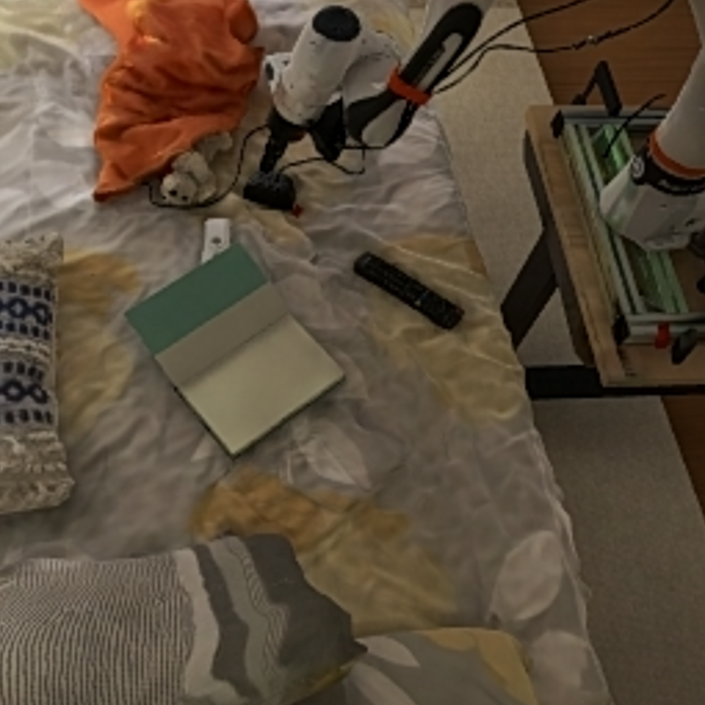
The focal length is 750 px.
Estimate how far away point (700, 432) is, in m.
2.043
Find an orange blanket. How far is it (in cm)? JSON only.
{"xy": [200, 29], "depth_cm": 143.1}
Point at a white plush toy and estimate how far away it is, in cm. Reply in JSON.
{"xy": [194, 189], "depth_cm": 138.1}
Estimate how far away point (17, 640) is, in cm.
85.8
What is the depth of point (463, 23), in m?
1.002
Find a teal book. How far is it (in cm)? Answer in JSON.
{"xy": [233, 335], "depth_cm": 124.9}
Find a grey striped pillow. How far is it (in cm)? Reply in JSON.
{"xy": [84, 645], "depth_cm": 86.9}
